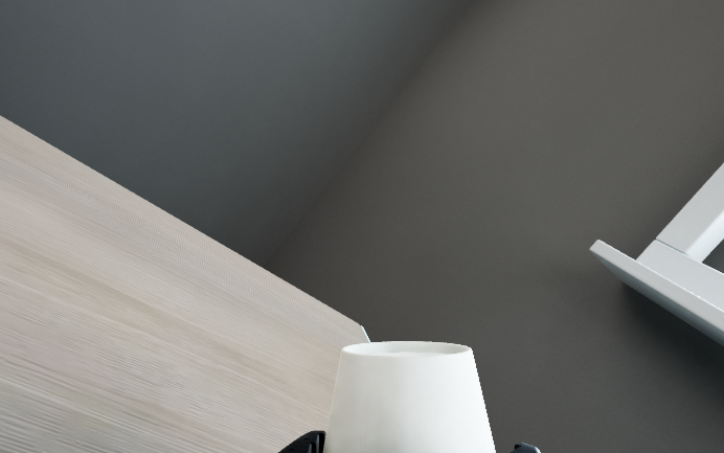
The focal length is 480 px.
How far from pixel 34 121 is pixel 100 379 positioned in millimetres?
1827

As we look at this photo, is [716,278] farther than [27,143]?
Yes

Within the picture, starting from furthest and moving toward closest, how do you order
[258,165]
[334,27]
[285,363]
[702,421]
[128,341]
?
[258,165], [334,27], [702,421], [285,363], [128,341]

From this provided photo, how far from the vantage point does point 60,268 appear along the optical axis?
0.861 ft

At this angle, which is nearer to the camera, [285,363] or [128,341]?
[128,341]

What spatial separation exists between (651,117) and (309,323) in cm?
93.7

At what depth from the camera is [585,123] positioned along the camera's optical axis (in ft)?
3.760

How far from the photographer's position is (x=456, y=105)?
1.634 meters

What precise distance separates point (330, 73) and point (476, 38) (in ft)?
1.899

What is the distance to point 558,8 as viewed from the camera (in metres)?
1.477

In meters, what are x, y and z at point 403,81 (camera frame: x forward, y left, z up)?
(2.020, -0.175, 0.616)

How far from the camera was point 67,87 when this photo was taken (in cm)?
165.6

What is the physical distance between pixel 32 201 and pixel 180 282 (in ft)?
0.337

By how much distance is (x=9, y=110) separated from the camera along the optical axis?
5.354 ft

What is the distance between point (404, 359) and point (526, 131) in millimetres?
1258

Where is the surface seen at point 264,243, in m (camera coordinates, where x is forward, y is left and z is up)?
(2.122, 0.432, -0.073)

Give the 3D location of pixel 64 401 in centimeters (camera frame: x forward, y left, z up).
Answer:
(19.5, 12.0, -7.0)

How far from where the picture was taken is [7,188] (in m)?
0.291

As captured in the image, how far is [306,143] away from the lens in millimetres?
1999

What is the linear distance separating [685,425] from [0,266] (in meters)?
0.839

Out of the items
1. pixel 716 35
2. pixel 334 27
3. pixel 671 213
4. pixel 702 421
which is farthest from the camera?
pixel 334 27

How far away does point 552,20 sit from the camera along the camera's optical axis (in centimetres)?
146.6

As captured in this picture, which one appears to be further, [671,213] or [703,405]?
[671,213]
